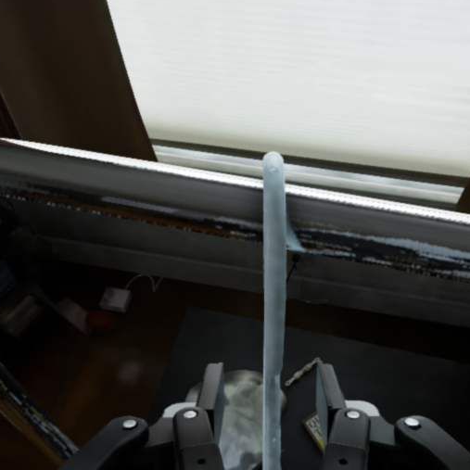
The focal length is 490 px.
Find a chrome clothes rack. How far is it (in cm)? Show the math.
Location: (409, 238)
Edge pixels: (448, 278), (459, 212)
Size in pixels = √((459 − 448)² + (278 − 212)²) = 67 px
True size ≈ 2.1 cm
Distance = focal length × true size ÷ size in pixels = 490 × 2.1 ÷ 67 = 15.4 cm
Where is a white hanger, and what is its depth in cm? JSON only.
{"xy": [271, 277], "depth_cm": 14.6}
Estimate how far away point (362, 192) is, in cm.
133.3
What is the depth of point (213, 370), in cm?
19.8
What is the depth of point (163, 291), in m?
2.025
